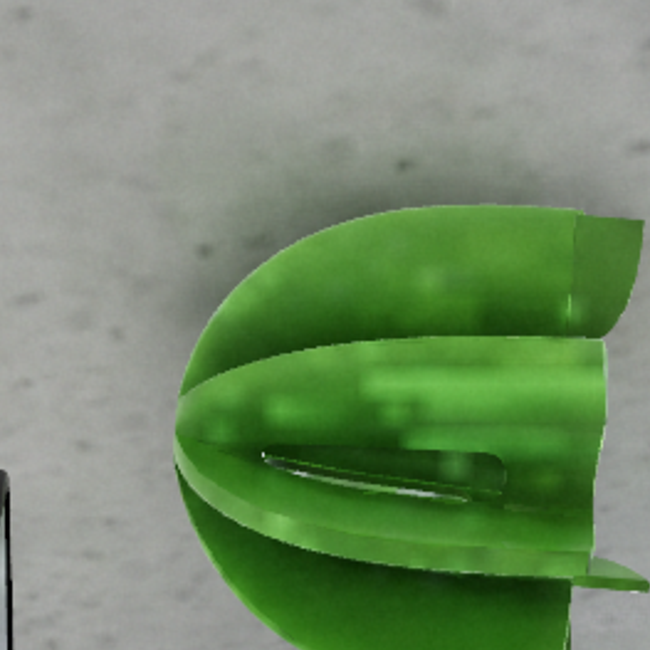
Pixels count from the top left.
Input: I'd like the distance from the camera to point (428,468).
Output: about 213 millimetres
Input: If I drew a straight line from point (263,438) to point (406,418), how long would it be?
Output: about 18 millimetres
Input: Distance from point (428,468) to point (493,374)?
Output: about 46 millimetres
Input: What depth does the camera see point (233,552) at?
Output: about 188 millimetres
Input: Say the depth of point (263,438).
Output: about 184 millimetres
